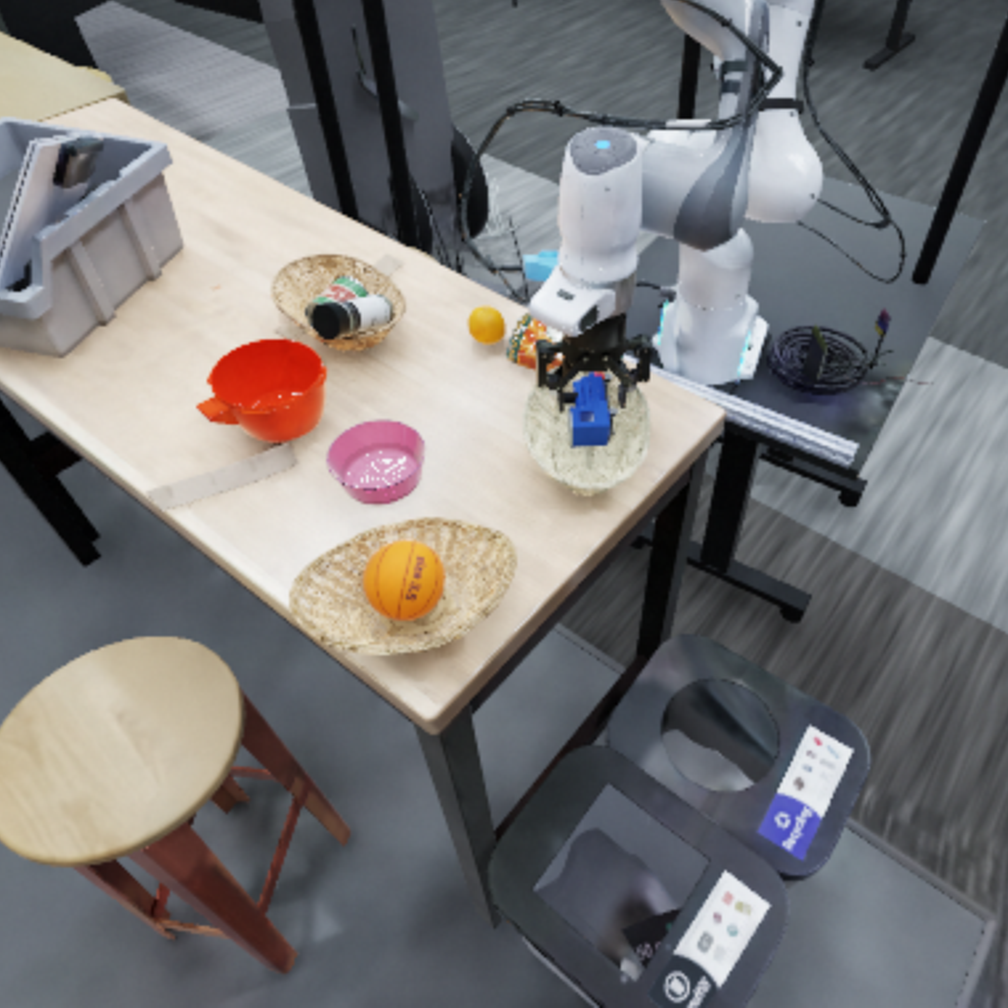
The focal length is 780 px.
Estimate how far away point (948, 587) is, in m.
2.171
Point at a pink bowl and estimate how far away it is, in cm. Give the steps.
Position in the image: (383, 449)
Edges: (326, 462), (423, 462)
Size in pixels = 423 - 326 = 97 px
Real size ≈ 11.8 cm
Distance = focal length × real size / size in pixels = 780 × 11.8 / 97 = 94.9 cm
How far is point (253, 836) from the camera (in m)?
1.658
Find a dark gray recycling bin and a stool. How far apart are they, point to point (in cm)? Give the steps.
Dark gray recycling bin: pixel (799, 767), depth ≈ 125.1 cm
Stool: pixel (112, 762), depth ≈ 106.8 cm
Difference across the image ≈ 98.4 cm
Depth difference = 125.1 - 106.8 = 18.3 cm
Total distance = √(difference across the image² + depth difference²) = √(98.4² + 18.3²) = 100.1 cm
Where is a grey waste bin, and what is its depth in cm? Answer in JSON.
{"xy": [608, 828], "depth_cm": 146.4}
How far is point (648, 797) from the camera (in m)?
1.200
